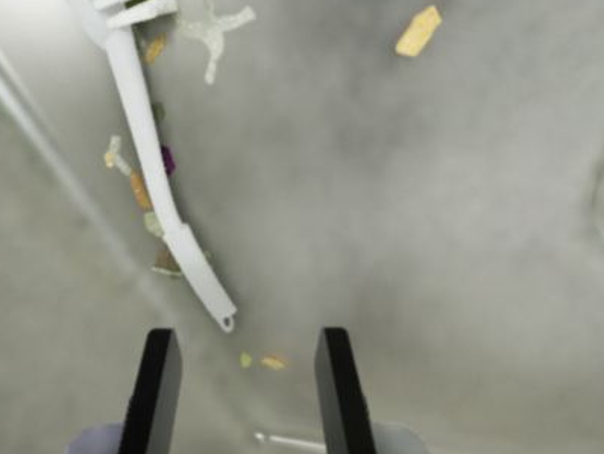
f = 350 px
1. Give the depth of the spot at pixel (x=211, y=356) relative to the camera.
roughly 298 mm
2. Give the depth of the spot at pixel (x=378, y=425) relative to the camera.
roughly 77 mm
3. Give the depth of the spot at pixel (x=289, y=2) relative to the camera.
roughly 141 mm
